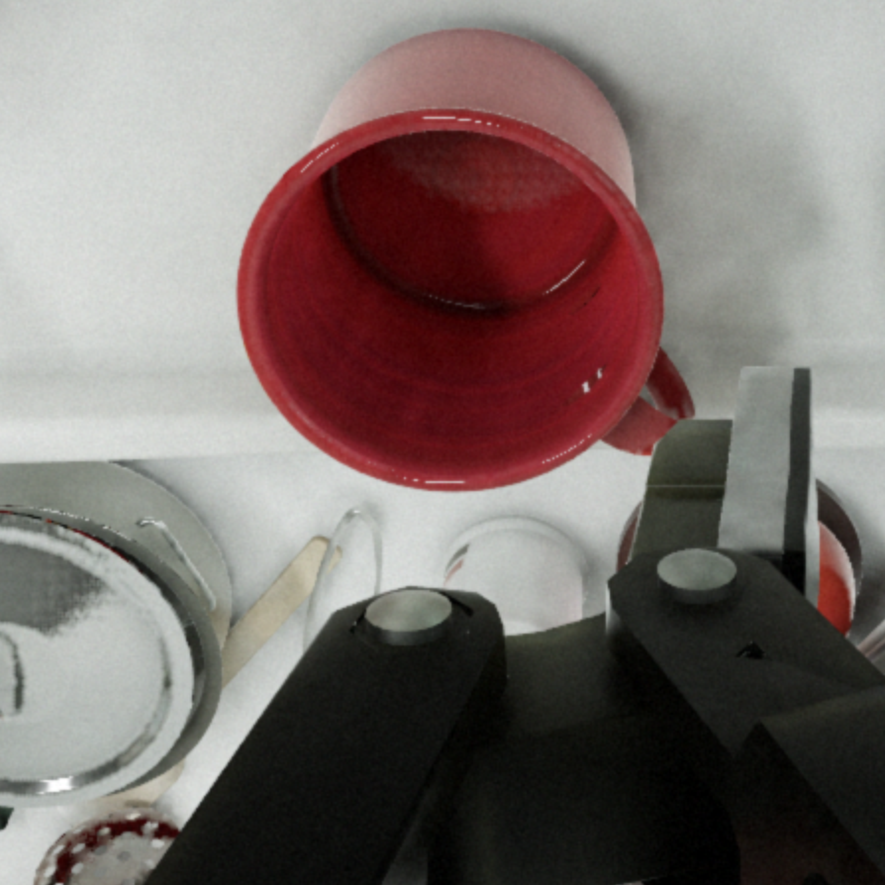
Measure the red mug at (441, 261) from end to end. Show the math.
Actual size: about 10.7 cm
Endpoints: (390, 46), (495, 488)
Apparent size = sqrt((495 - 390)^2 + (488 - 46)^2) = 454 px
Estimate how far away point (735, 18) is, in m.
0.439
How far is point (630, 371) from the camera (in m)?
0.396
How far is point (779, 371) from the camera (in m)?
0.156
